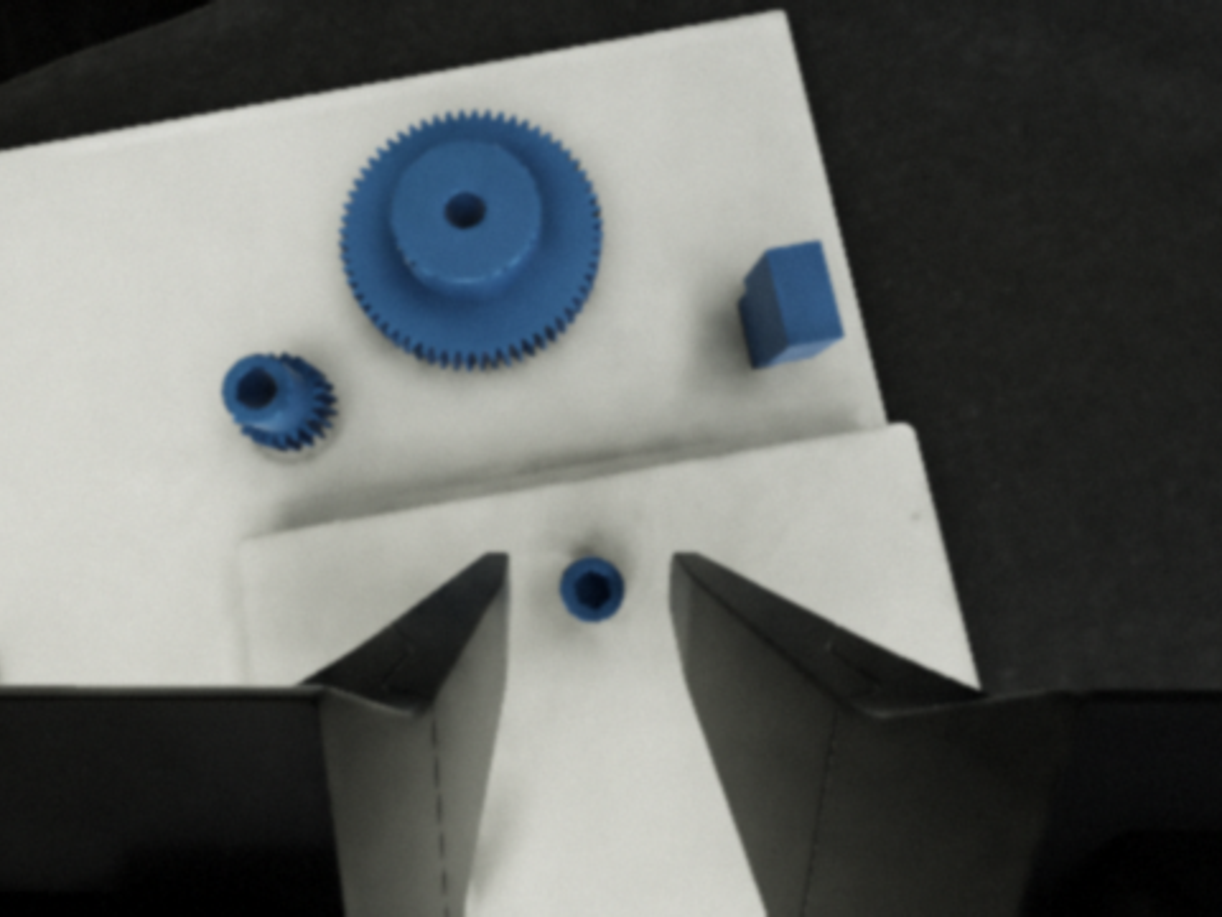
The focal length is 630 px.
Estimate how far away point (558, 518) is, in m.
0.137
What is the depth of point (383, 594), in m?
0.136
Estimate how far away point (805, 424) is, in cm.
15.1
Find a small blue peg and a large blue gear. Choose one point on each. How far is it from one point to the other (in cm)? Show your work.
Small blue peg: at (589, 582), depth ≈ 12.5 cm
Large blue gear: at (436, 253), depth ≈ 13.8 cm
Offset in the image plane ≈ 7.6 cm
Depth offset = 13.8 - 12.5 = 1.3 cm
Distance = sqrt(offset in the image plane^2 + depth offset^2) = sqrt(7.6^2 + 1.3^2) = 7.7 cm
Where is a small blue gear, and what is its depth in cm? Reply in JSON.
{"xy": [281, 401], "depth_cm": 13.5}
